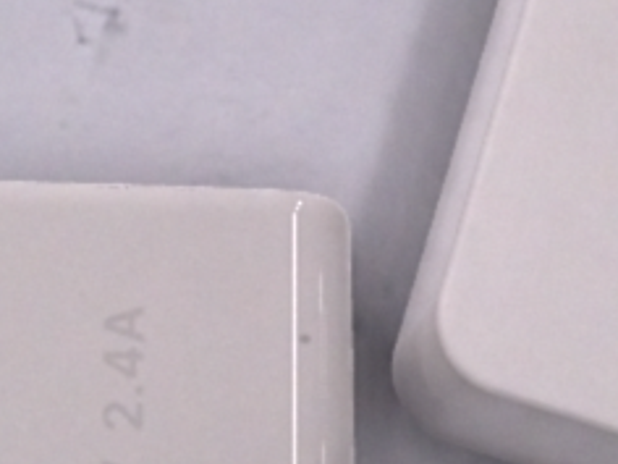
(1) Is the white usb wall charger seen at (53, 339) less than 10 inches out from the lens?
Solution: yes
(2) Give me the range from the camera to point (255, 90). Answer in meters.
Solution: ~0.215 meters
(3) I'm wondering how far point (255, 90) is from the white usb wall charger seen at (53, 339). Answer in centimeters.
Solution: ~5.3 centimeters
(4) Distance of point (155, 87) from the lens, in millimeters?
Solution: ~213 millimeters
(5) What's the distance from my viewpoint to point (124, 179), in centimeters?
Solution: ~21.0 centimeters
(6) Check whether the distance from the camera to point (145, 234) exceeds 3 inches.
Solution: yes
